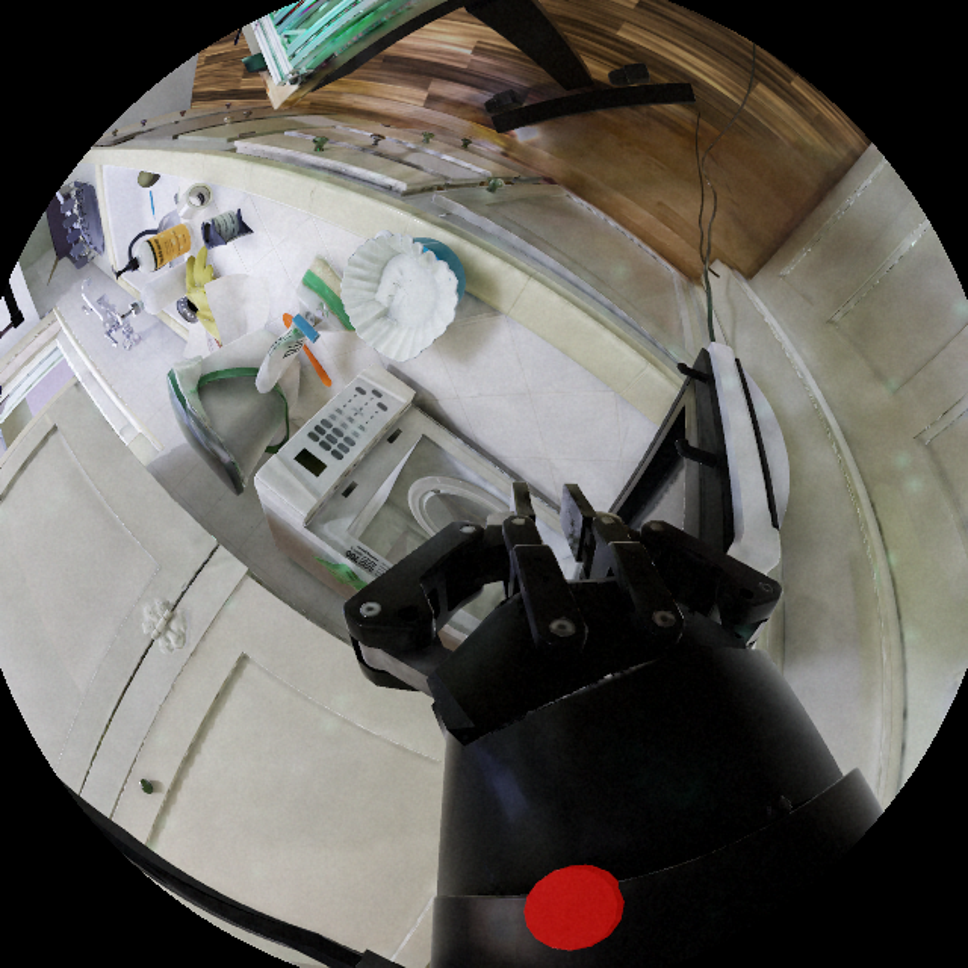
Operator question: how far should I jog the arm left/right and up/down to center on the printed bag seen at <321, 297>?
Just 0.236 m left and 0.152 m up.

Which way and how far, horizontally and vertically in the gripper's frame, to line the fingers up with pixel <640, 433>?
The gripper should go 0.167 m right and 0.023 m down.

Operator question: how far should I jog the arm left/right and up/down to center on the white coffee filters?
Just 0.125 m left and 0.125 m up.

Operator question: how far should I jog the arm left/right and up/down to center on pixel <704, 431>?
Just 0.130 m right and 0.025 m up.

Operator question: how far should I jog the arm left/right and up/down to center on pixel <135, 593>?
Just 0.414 m left and 0.131 m down.

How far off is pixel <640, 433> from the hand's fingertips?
About 0.293 m.

